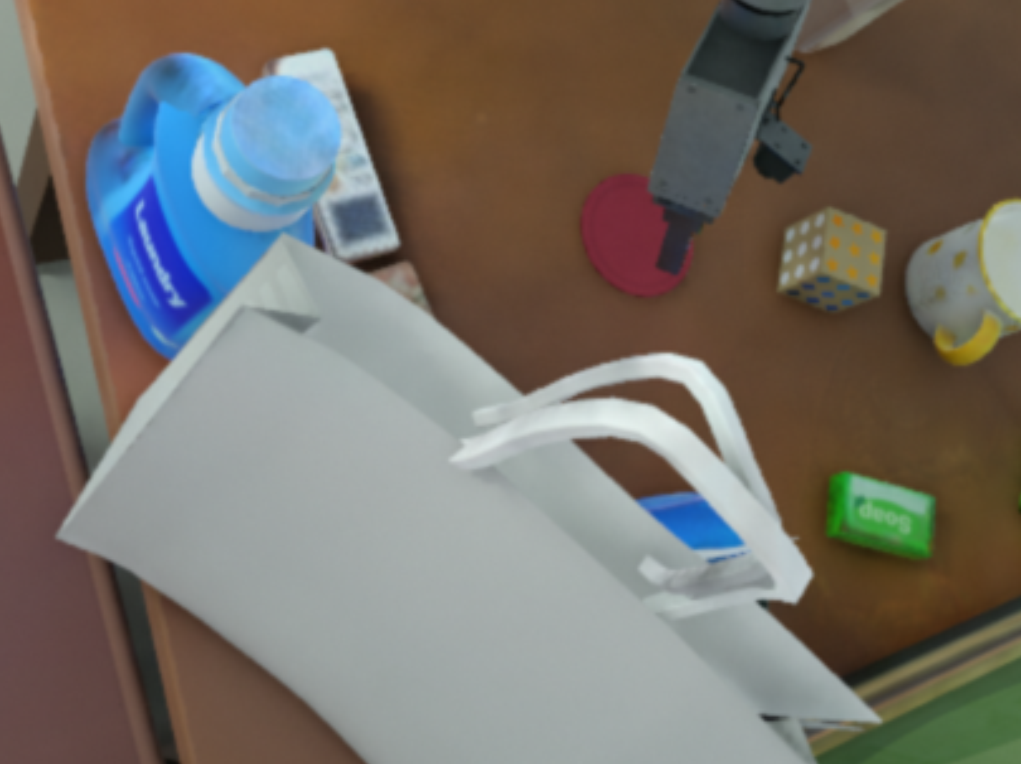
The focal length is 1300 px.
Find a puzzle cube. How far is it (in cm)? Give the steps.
Location: (815, 271)
Edge pixels: (781, 253), (881, 266)
Size in pixels = sqrt((881 - 781)^2 + (266 - 253)^2) = 101 px
Actual size: about 7.2 cm
Distance from the camera = focal length * actual size / size in pixels = 1300 * 7.2 / 101 = 92.7 cm
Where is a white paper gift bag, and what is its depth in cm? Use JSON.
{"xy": [495, 568], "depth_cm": 50.5}
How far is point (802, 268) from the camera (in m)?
0.936
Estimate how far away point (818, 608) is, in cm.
90.7
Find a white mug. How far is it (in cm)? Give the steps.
Location: (1012, 268)
Edge pixels: (966, 224), (1018, 330)
Size in pixels = sqrt((1018 - 966)^2 + (330 - 224)^2) = 118 px
Actual size: about 8.7 cm
Distance from the camera = focal length * actual size / size in pixels = 1300 * 8.7 / 118 = 95.8 cm
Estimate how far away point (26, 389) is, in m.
0.772
